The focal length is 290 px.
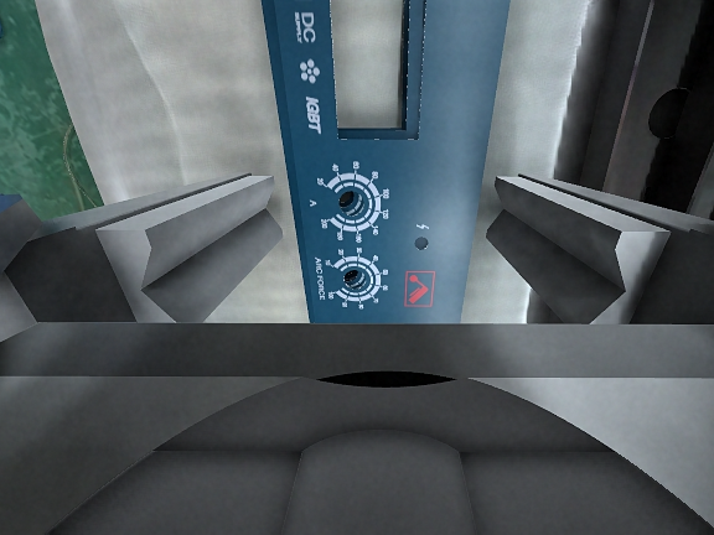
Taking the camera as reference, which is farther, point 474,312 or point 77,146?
point 77,146

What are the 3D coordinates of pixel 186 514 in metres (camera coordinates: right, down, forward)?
(-0.009, 0.014, 0.017)

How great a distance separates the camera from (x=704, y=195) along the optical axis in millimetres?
87

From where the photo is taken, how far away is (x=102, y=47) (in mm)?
112

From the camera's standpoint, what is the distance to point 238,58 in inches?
3.62

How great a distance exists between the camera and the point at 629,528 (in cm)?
1.4

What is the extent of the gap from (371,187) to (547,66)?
6.7 centimetres

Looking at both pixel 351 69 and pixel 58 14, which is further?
pixel 58 14

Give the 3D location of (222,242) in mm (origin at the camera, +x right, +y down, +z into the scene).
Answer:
(-32, -6, 75)

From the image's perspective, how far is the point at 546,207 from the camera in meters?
0.059

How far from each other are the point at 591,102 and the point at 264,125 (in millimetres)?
110

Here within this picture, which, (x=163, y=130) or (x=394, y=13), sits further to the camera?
(x=163, y=130)

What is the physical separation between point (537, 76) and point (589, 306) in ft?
0.261

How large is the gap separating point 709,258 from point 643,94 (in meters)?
0.081

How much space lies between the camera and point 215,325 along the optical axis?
0.022 metres

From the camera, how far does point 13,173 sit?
0.947 meters

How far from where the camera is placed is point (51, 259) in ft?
0.139

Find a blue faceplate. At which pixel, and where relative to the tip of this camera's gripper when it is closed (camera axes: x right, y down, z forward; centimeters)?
[278, 79], offset (-3.4, -3.1, -1.8)
